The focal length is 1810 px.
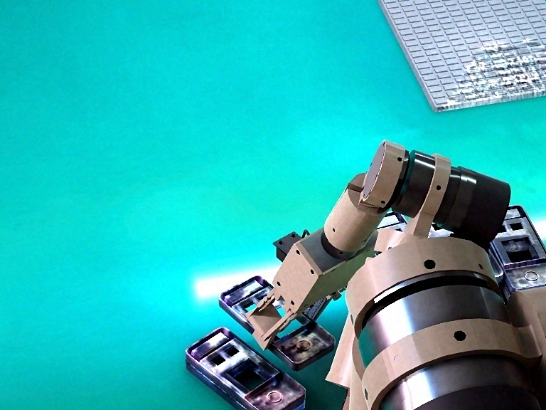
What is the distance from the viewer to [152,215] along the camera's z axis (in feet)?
6.78

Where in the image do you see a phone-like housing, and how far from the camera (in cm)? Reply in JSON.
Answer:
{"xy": [284, 386], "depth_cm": 183.5}

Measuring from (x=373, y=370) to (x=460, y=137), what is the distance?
97.0 cm

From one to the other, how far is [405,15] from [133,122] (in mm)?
407

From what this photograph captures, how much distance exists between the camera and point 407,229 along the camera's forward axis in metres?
1.59

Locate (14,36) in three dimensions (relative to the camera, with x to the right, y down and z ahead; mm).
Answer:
(-334, -217, 2334)

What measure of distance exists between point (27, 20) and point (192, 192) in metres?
0.42

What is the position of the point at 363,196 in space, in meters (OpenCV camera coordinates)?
(0.079, -0.008, 1.582)

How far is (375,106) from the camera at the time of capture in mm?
2220

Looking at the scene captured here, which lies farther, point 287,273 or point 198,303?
point 198,303

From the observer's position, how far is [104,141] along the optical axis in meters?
2.17

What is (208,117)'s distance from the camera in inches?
86.81

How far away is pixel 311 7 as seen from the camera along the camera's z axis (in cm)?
238.3

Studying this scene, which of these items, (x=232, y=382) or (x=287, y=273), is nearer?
(x=287, y=273)

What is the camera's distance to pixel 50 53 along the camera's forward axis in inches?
90.76

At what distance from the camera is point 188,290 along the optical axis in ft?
6.47

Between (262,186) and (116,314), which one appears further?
(262,186)

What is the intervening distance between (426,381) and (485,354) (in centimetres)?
4.5
